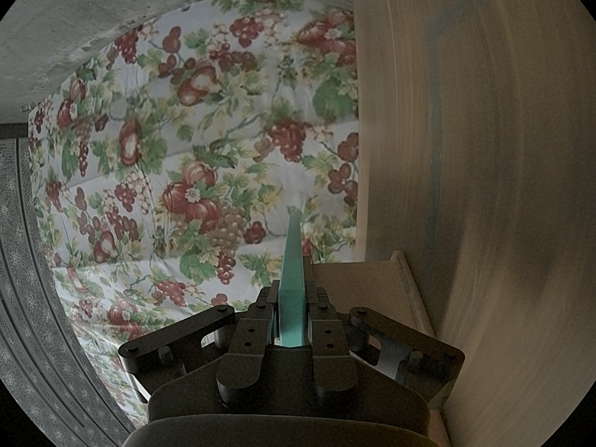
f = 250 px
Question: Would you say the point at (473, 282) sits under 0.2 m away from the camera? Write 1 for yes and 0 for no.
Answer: 1

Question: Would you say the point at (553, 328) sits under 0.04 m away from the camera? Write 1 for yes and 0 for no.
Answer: 0

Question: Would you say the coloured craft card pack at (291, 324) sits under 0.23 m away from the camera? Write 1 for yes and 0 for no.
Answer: 1

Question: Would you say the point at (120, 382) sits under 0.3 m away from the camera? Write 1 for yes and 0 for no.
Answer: 0

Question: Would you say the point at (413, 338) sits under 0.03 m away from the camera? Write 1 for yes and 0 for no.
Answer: 0

